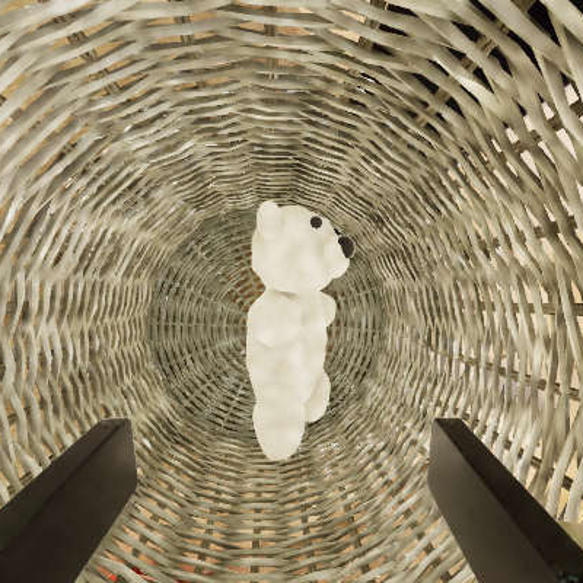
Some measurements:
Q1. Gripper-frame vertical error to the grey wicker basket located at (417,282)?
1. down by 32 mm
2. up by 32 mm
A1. 2

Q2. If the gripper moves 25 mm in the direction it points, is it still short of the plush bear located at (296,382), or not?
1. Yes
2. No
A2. 1

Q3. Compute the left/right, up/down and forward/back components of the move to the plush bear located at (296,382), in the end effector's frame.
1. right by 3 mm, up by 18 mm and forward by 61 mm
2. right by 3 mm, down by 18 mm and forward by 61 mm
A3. 2

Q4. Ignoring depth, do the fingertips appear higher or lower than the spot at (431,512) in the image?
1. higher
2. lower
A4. 1

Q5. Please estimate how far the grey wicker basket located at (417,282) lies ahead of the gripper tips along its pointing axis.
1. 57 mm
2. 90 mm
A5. 2

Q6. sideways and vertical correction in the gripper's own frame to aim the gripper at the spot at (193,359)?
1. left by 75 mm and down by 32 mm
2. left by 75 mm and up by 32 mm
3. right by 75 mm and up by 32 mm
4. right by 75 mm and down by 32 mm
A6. 1

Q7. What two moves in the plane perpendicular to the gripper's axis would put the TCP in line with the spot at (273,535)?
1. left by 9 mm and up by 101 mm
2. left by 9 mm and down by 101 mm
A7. 2

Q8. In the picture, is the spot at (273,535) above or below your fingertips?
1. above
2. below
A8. 2

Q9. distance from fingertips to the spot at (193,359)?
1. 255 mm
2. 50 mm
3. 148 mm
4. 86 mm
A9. 3

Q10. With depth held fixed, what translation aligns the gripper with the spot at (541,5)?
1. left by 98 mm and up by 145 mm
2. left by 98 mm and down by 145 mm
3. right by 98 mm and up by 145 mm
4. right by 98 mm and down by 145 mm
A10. 3

